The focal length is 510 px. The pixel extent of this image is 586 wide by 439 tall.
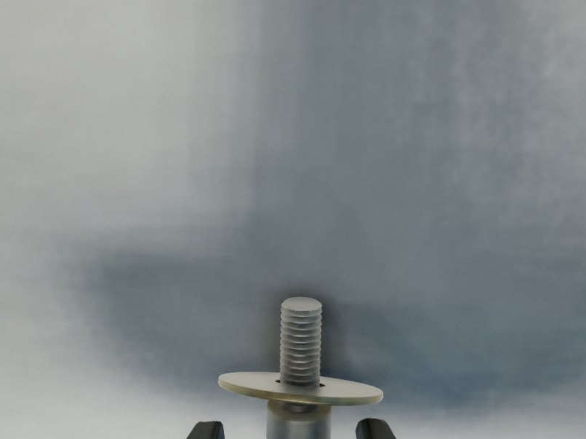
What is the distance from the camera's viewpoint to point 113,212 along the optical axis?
9.3 centimetres

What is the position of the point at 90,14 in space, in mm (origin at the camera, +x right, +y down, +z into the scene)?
(-29, -29, 73)

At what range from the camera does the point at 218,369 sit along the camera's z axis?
0.118m

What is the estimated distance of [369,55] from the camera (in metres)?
0.074

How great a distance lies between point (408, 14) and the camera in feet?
0.232

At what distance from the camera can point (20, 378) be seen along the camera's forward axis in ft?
0.411

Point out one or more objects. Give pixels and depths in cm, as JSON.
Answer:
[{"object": "bolt", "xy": [296, 345], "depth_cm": 9.5}, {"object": "washer", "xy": [231, 381], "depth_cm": 9.3}]

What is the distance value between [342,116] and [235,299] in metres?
0.045

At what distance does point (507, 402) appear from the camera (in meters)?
0.118

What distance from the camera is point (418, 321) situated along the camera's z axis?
0.105 meters

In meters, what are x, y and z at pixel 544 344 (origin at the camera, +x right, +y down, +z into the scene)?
(0.052, 0.026, 0.106)

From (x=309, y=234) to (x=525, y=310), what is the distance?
0.046 meters

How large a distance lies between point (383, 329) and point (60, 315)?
71 millimetres

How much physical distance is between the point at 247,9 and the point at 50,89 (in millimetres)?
34

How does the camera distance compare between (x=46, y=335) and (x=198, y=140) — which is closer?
(x=198, y=140)

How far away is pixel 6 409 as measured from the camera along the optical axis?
0.134 meters

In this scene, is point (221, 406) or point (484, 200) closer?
point (484, 200)
